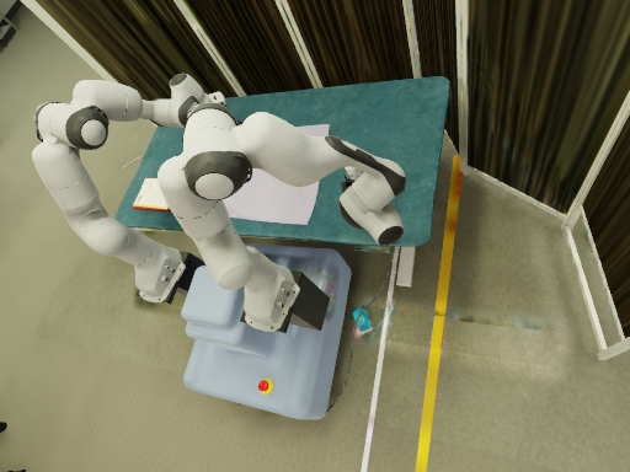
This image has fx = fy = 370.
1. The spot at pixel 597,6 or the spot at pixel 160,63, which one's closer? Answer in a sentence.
The spot at pixel 160,63 and the spot at pixel 597,6 differ in depth, and the closer of them is the spot at pixel 597,6.
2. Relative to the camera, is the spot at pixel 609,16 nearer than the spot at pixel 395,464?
yes
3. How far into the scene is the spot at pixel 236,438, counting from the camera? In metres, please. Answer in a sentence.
The image puts the spot at pixel 236,438 at a depth of 1.81 m.
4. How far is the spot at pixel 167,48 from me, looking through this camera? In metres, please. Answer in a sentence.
The camera sees the spot at pixel 167,48 at a depth of 1.96 m.
